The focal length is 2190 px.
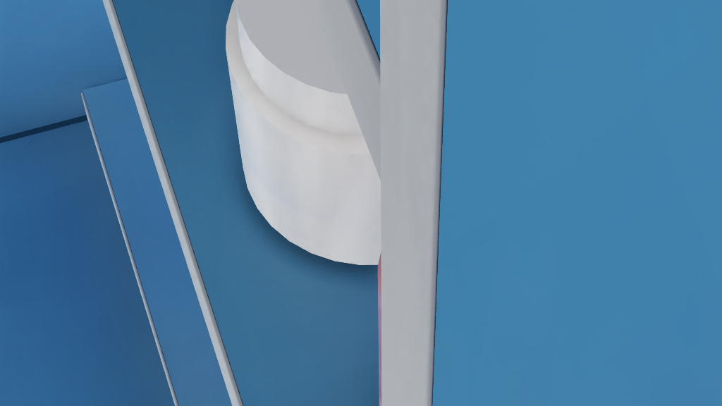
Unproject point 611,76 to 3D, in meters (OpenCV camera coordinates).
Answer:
(0.021, -0.010, 0.180)

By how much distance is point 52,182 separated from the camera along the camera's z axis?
754mm

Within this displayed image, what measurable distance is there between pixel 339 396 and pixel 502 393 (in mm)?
245

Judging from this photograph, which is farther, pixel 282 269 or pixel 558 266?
pixel 282 269

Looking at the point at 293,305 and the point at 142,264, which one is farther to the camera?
the point at 142,264

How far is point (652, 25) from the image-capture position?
0.576 feet

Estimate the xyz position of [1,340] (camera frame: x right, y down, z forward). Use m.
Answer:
(-0.119, 0.045, 0.721)

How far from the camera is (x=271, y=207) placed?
474 mm

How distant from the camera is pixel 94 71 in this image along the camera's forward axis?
0.750m

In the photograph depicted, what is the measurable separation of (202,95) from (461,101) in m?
0.336

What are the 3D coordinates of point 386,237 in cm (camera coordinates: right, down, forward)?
(0.3, 0.3, 21.5)

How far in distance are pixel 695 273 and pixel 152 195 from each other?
527mm

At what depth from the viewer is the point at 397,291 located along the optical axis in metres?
0.217

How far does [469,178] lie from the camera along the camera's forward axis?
18.6 cm

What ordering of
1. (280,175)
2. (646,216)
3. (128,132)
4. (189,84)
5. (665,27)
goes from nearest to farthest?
(665,27) → (646,216) → (280,175) → (189,84) → (128,132)

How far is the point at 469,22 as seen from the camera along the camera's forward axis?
0.167 m

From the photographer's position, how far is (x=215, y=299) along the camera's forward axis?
479 millimetres

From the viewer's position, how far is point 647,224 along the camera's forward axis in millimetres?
203

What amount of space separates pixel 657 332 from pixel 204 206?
0.912 feet

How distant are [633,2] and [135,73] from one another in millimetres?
348

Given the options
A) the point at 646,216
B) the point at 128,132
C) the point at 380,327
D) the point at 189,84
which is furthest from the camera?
the point at 128,132

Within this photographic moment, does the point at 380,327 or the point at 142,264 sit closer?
the point at 380,327
